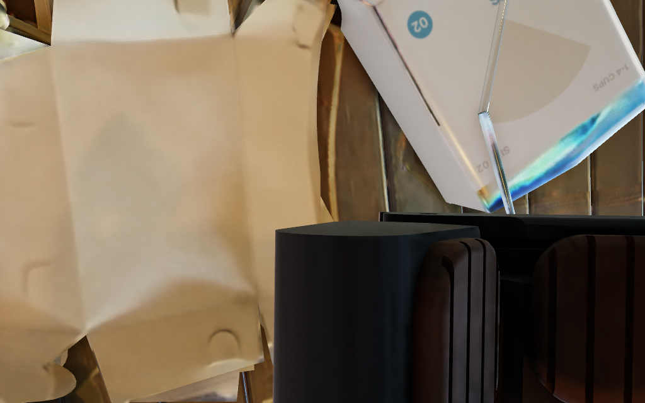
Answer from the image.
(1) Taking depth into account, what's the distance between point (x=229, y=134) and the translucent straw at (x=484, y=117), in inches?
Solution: About 5.6 in
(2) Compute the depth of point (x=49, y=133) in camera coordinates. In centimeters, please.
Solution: About 30.1 cm
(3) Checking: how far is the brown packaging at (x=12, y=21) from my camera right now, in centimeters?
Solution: About 29.4 cm
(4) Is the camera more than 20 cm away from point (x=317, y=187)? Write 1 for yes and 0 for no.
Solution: 1
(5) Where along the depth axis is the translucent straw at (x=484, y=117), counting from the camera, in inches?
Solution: About 13.5 in
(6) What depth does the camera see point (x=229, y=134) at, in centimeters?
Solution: About 32.7 cm
